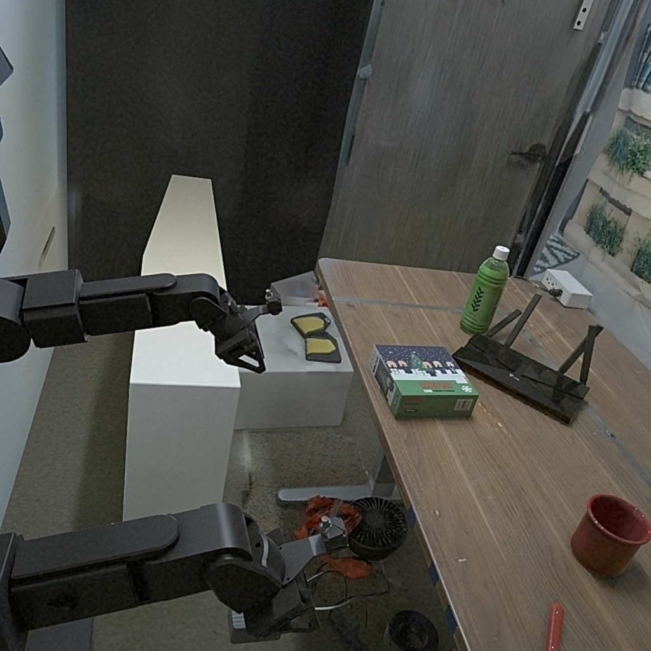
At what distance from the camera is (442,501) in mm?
973

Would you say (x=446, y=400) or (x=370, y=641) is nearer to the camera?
(x=446, y=400)

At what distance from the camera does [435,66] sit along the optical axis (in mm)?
2628

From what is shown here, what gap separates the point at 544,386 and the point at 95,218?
2.07m

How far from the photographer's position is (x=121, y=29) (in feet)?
7.54

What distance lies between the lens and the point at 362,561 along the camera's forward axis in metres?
1.88

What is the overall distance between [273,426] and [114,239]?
110.3 centimetres

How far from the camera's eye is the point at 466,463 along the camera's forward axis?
1.06 metres

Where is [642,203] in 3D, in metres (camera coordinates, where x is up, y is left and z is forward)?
(0.301, -0.778, 1.546)

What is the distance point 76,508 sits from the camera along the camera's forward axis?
74.13 inches

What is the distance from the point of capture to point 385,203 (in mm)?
2922

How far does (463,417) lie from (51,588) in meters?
0.79

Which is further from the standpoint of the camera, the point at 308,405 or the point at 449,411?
the point at 308,405

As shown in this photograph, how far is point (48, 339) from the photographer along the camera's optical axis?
985 millimetres

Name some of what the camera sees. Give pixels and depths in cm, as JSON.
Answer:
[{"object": "red cup", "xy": [603, 525], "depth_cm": 96.1}, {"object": "black ribbed disc", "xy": [381, 524], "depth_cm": 194.9}, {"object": "fork", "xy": [552, 644], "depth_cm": 78.0}, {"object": "green bottle", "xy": [486, 304], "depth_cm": 140.5}, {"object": "white power box", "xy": [573, 294], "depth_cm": 166.8}, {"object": "black wireless router", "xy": [488, 359], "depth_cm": 131.5}]

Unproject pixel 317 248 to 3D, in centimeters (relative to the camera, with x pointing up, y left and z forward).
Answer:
(35.6, 3.7, 292.6)

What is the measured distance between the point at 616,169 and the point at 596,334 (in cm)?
61.7
